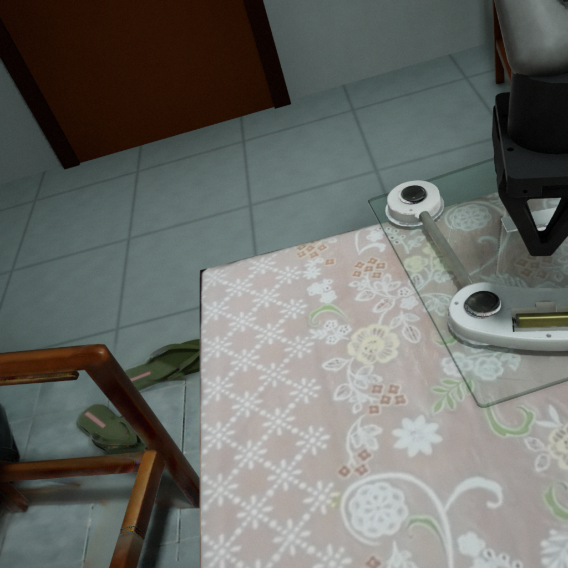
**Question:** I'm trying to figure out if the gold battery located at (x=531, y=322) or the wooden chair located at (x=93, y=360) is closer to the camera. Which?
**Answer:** The gold battery.

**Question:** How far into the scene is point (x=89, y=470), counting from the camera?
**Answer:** ~127 cm.

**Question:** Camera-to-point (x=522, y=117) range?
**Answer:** ~38 cm.

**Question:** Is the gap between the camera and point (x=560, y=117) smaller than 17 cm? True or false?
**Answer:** False.

